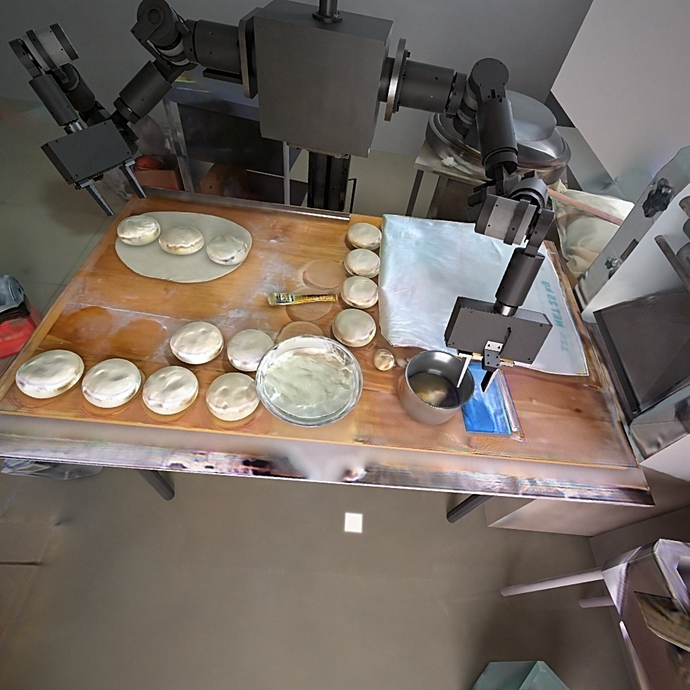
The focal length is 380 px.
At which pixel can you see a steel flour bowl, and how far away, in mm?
(317, 381), 768 mm

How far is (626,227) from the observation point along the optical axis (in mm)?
881

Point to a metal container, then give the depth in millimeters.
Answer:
(437,394), 791 millimeters

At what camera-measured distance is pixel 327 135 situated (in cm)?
96.3

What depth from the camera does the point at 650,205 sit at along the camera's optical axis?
0.768 m

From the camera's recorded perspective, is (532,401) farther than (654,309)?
No

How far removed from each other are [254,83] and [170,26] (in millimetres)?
202

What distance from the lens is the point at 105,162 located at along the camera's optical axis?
875mm

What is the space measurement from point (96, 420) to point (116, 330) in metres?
0.202

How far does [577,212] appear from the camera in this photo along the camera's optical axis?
3.785ft

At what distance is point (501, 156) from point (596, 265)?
1.357ft

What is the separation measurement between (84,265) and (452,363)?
89.7 cm

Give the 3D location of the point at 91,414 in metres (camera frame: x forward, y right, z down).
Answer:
(0.705, -0.471, 0.128)

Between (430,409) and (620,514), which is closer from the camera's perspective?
(430,409)

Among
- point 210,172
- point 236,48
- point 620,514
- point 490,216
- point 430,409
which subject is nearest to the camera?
point 490,216

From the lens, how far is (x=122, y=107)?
39.13 inches

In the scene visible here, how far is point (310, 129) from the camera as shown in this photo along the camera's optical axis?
959 millimetres

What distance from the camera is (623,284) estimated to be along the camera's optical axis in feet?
3.064

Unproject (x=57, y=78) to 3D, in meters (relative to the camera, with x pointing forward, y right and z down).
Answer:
(0.836, -0.633, -0.587)
